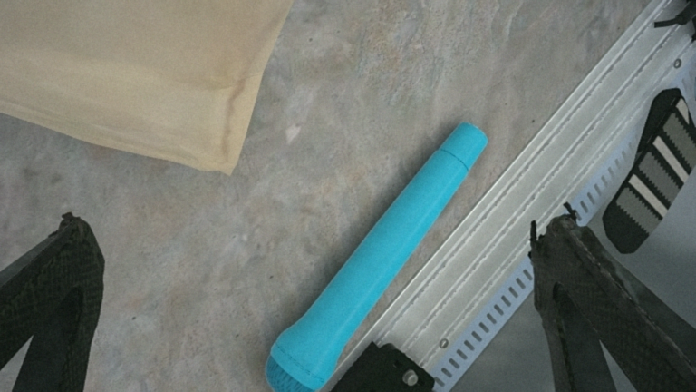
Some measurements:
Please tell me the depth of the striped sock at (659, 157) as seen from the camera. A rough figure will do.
53 centimeters

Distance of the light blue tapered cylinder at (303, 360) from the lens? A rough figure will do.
36 centimeters

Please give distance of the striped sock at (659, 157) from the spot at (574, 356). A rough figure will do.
51 centimeters

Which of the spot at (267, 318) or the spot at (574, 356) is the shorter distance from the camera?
The spot at (574, 356)

